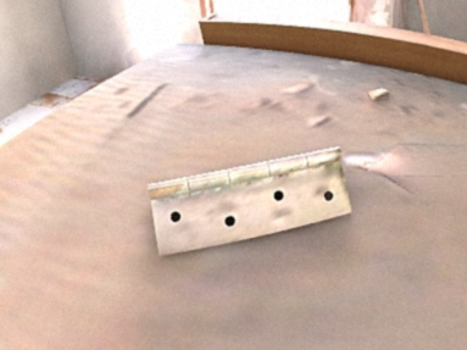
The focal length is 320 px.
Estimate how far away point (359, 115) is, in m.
0.236
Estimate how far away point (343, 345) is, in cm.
10.2
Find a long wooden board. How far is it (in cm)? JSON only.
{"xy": [226, 31], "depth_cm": 39.5}
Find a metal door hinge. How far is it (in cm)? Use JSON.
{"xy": [303, 200], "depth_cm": 15.6}
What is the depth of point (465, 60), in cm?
25.8
